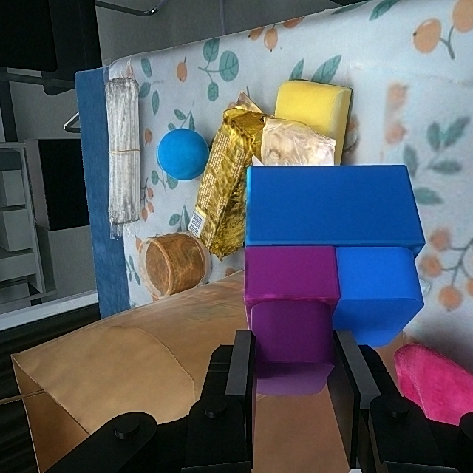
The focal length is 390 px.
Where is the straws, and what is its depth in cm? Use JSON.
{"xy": [128, 216], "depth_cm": 61.0}
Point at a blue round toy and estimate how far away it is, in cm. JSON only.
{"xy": [191, 157], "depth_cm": 45.9}
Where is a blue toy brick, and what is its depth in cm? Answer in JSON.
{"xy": [276, 209], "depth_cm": 14.3}
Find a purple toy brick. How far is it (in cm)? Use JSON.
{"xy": [284, 288], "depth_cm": 12.7}
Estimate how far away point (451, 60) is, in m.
0.288
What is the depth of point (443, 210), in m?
0.312
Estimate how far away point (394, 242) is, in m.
0.136
